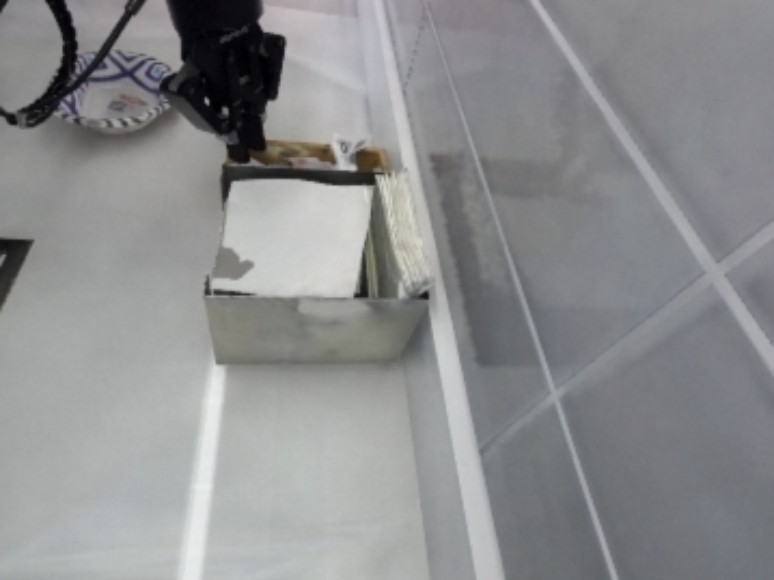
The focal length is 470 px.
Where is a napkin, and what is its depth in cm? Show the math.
Pixel: (287, 255)
Opposite edges: (224, 232), (364, 244)
Size in the image = √((364 - 224)² + (244 - 232)²) = 141 px
Real size ≈ 11.3 cm
Distance = focal length × real size / size in the image = 470 × 11.3 / 141 = 37.7 cm
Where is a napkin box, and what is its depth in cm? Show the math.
Pixel: (302, 322)
Opposite edges: (207, 318), (409, 334)
Size in the image = √((409 - 207)² + (334 - 318)²) = 203 px
Real size ≈ 16.3 cm
Distance = focal length × real size / size in the image = 470 × 16.3 / 203 = 37.7 cm
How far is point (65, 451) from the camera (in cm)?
34.8
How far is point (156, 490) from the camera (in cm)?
34.2
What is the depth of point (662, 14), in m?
0.167
